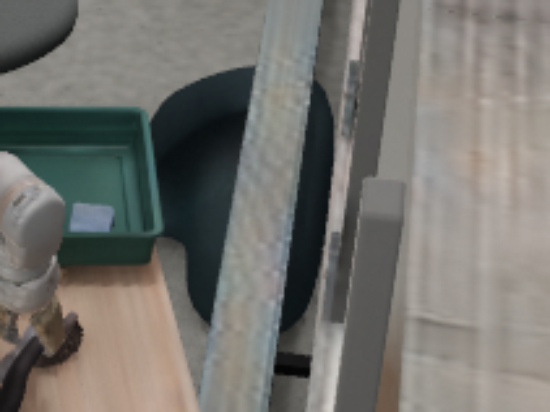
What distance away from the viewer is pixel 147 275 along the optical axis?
10.552 feet

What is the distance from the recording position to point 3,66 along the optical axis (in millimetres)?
3580

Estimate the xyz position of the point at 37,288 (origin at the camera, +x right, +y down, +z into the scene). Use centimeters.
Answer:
(-29.6, 10.3, 281.3)

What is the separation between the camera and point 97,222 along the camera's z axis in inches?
128.66

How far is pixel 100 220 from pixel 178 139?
2.326 feet

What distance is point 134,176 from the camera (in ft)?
11.185

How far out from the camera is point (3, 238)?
9.079 feet

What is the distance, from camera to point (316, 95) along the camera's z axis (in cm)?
409.2

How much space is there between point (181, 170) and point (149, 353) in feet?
3.099

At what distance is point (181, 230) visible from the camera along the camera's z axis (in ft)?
13.223

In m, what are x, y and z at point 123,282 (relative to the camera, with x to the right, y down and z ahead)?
(-0.214, 0.109, 3.196)

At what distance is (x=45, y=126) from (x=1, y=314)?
1.960 ft

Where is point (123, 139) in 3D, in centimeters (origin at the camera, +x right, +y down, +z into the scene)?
(-23.2, -10.2, 346.7)

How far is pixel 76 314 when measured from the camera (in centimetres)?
305.7

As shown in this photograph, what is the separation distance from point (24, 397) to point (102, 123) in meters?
0.614

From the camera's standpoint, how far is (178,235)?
4040 mm

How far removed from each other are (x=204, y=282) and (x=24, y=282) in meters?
1.047
